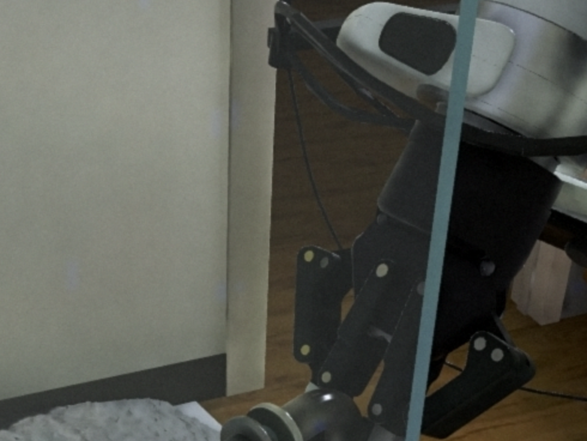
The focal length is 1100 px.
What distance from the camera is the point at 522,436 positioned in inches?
89.72

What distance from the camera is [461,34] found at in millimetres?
327

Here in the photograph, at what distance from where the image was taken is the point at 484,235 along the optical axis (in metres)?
0.48

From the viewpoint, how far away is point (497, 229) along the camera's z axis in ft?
1.58

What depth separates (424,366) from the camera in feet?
1.27

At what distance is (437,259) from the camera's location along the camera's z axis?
36.6 cm

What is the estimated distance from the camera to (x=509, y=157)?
1.577ft
